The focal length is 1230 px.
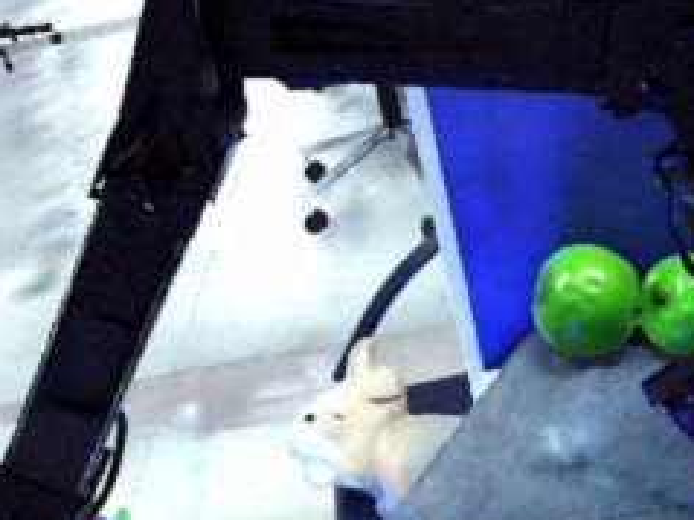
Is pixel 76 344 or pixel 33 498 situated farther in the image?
pixel 33 498

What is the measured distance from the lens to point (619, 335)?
88.6cm

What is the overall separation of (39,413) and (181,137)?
0.195 metres

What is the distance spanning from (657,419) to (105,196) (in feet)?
1.387

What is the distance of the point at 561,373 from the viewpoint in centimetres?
90.5

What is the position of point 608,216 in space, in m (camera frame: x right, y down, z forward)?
(0.200, -0.033, 0.936)

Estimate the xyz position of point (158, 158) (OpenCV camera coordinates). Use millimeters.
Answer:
(-89, -48, 591)

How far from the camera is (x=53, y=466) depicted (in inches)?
27.62

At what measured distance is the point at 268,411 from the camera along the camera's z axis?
2.481m

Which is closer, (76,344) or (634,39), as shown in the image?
(634,39)

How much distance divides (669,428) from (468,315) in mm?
210

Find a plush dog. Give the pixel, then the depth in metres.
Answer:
(341, 416), 1.324 metres

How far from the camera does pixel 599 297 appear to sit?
0.872 m

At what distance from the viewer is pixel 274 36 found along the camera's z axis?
0.583m

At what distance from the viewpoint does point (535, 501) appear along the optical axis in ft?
2.611

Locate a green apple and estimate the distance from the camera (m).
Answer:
(564, 309), 0.879 m

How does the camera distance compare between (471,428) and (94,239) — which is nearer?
(94,239)

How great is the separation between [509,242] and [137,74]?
1.456 feet

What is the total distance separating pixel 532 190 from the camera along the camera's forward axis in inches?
36.63
